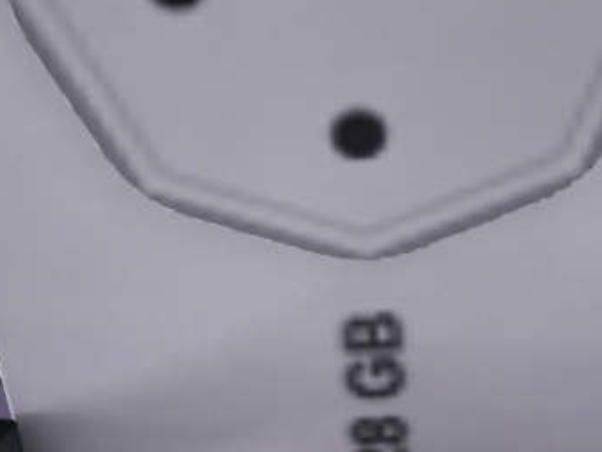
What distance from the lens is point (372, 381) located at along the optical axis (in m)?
0.11

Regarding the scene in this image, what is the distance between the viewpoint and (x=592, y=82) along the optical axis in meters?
0.09

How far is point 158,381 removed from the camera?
4.34 inches

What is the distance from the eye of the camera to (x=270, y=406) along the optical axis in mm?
111

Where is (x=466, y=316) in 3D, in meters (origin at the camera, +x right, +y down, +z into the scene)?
(0.016, 0.009, 0.104)

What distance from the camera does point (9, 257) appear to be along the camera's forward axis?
10.3 centimetres

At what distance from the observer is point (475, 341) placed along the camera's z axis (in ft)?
0.34

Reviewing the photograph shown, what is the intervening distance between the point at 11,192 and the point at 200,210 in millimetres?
17

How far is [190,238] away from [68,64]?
0.02 meters

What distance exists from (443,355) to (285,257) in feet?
0.06

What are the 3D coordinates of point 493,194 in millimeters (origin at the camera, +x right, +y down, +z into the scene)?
(17, -3, 95)

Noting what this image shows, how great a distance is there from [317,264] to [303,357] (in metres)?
0.01

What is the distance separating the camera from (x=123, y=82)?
91 millimetres

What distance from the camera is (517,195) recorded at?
95 mm

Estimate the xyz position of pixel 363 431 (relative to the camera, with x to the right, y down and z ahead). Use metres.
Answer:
(0.007, 0.021, 0.112)

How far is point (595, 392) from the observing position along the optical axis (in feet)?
0.35
